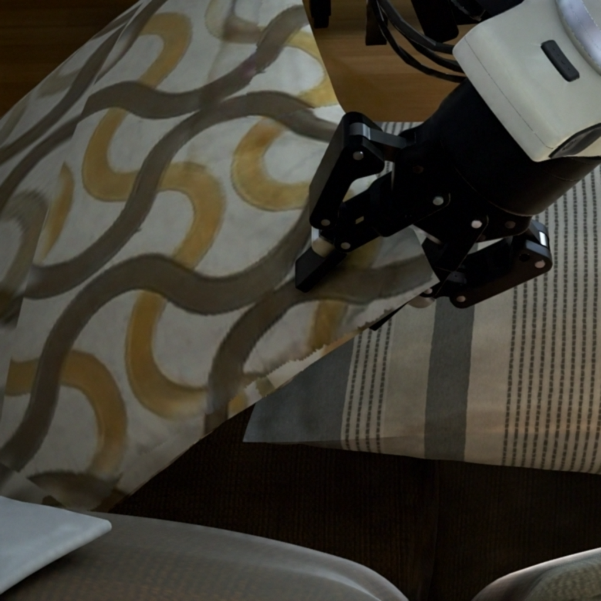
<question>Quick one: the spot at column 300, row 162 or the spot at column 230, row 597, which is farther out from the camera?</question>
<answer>spot at column 300, row 162</answer>
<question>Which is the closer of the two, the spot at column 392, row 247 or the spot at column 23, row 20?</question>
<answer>spot at column 392, row 247</answer>
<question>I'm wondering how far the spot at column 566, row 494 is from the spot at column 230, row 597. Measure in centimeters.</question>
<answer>61.1</answer>
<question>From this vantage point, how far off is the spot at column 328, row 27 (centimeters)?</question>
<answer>253.3</answer>
